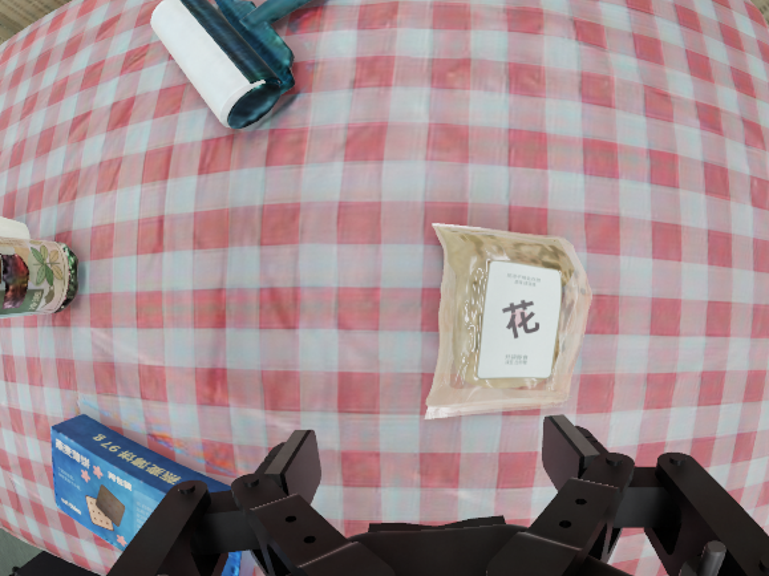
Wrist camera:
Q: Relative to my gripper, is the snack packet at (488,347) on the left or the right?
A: Right.
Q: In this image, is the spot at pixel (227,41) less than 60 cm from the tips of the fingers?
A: Yes.
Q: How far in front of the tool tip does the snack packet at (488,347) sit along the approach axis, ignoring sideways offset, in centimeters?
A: Approximately 8.7 cm.
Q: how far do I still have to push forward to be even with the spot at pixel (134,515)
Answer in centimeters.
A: Approximately 8.4 cm.
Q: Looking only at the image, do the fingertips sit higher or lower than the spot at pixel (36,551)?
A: Higher.
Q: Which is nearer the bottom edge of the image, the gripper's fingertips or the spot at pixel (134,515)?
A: The spot at pixel (134,515).
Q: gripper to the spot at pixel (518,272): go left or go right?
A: Right.
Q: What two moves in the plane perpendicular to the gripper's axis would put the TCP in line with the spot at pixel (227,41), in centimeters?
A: 14.6 cm to the left, 24.2 cm up.
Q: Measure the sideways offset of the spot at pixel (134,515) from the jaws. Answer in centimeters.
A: 24.1 cm to the left.
